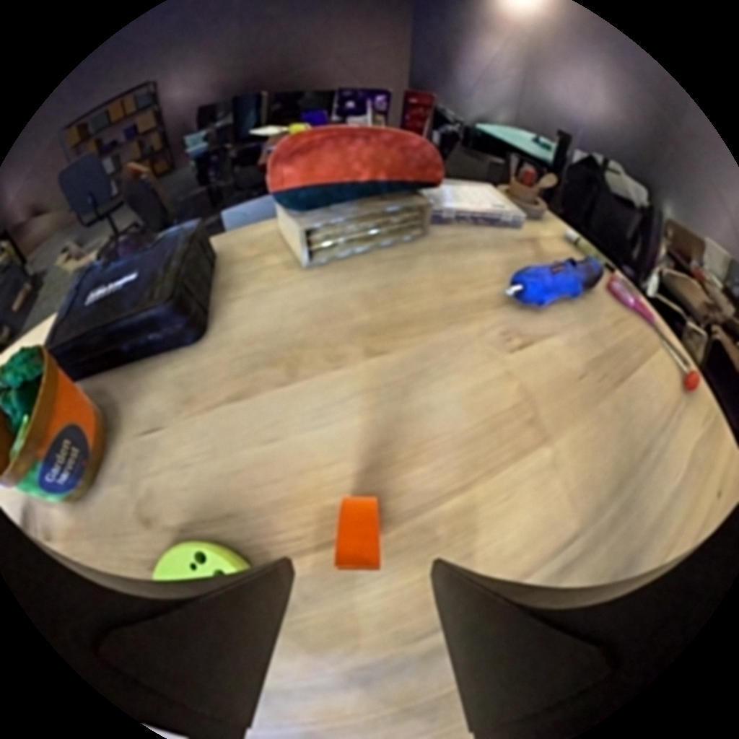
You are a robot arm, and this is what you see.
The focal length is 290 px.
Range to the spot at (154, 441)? 20.6 centimeters
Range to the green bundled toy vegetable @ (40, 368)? 13.7 centimeters
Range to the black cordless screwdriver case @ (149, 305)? 21.1 centimeters
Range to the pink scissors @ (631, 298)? 32.1 centimeters
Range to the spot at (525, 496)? 19.0 centimeters
